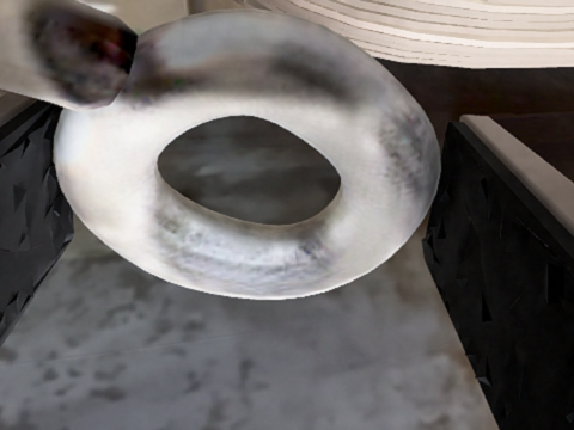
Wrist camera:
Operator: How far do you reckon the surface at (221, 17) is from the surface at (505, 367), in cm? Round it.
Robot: Approximately 5 cm
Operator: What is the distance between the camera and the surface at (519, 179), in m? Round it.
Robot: Approximately 0.07 m
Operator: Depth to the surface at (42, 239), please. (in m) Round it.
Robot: Approximately 0.08 m
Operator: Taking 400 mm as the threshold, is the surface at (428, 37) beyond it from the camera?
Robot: No
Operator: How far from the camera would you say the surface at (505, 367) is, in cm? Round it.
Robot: Approximately 6 cm
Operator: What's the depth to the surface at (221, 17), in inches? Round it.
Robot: Approximately 3 in
